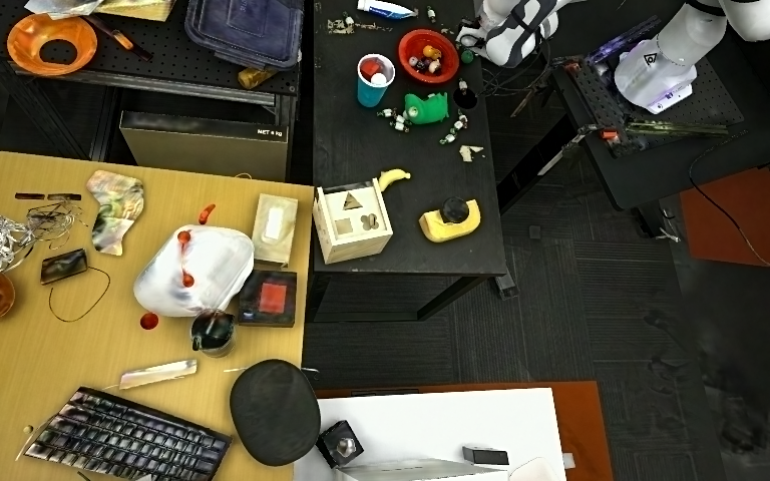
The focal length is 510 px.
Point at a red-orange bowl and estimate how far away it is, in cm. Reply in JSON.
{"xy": [423, 39], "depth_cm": 147.7}
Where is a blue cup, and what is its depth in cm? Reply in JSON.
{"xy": [374, 92], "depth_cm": 132.1}
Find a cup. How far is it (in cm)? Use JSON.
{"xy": [218, 339], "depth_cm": 97.6}
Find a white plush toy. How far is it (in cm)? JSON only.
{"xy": [191, 275], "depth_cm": 94.3}
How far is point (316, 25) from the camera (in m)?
1.455
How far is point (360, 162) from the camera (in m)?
1.341
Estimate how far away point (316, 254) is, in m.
1.234
